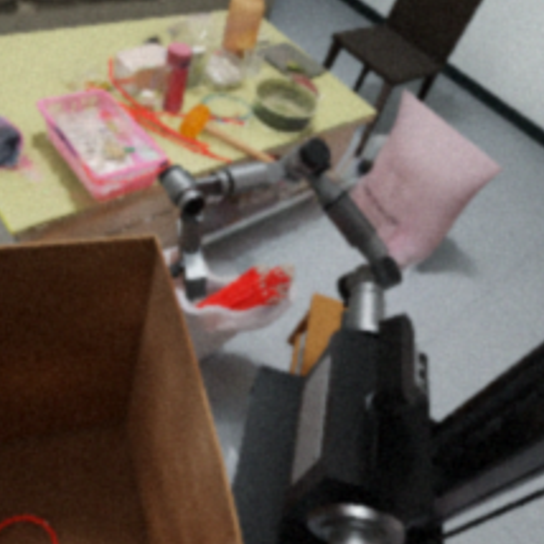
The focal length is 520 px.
In this image, the depth of the pink plastic basket seen at 100,184 is roughly 1.25 meters.
Between the pink cushion seen at 405,219 and the orange-brown bottle seen at 240,6, the one that comes first in depth is the orange-brown bottle.
The camera sees pixel 265,209 at a depth of 2.00 meters.
The estimated distance from the orange-brown bottle seen at 240,6 to the pink cushion seen at 405,219 is 1.01 meters.
